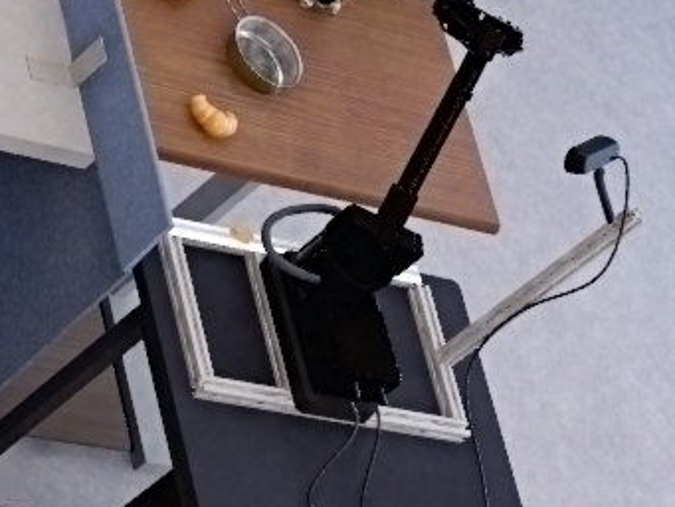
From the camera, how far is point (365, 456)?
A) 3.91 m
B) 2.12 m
A
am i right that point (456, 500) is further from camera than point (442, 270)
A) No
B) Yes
A
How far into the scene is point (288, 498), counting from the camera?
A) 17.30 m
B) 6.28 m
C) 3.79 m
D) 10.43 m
C
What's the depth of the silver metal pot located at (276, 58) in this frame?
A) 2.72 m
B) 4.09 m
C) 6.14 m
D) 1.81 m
B
